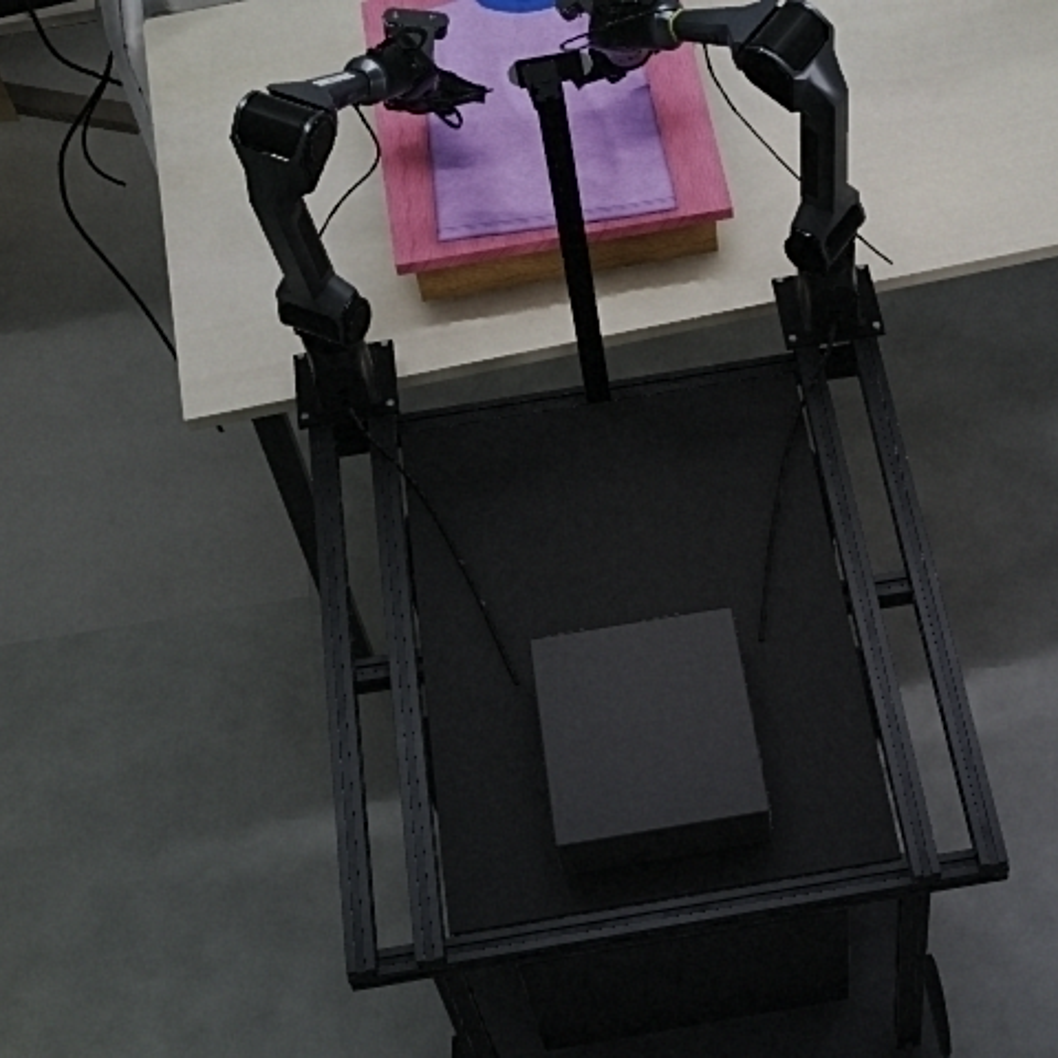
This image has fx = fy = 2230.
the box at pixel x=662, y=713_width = 0.8 feet
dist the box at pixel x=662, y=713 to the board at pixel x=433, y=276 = 2.3 feet
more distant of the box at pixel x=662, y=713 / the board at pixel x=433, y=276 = the board
